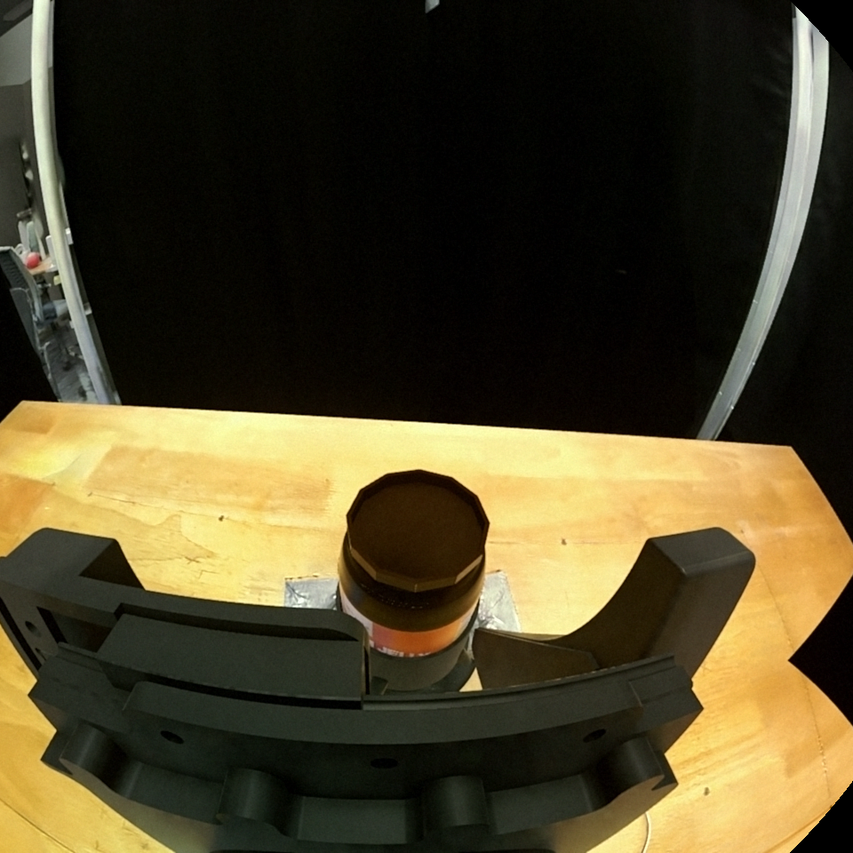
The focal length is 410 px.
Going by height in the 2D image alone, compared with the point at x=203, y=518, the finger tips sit lower.
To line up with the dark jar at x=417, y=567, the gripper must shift right.
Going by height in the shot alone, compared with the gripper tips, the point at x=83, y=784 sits lower.
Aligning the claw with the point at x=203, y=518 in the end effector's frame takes 15.4 centimeters left and 5.3 centimeters down.
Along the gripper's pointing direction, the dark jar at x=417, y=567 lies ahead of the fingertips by 1.8 centimeters.
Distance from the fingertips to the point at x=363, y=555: 3.6 centimeters.
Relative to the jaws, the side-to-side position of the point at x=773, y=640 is 34.2 centimeters right.
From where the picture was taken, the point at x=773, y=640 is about 19.9 centimeters away.
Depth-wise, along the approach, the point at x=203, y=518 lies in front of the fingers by 17.3 centimeters.
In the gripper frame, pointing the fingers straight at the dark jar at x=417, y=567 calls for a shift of 1.5 centimeters right and 2.4 centimeters up.
